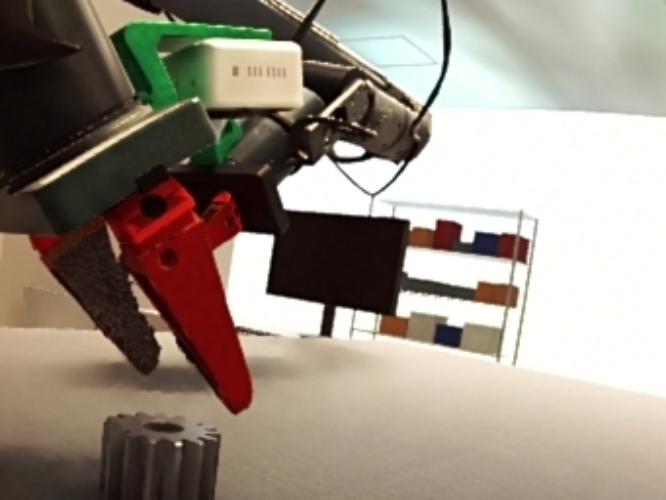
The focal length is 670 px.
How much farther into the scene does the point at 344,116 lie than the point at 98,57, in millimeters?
366 mm
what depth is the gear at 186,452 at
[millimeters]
214 mm
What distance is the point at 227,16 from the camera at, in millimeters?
771 mm
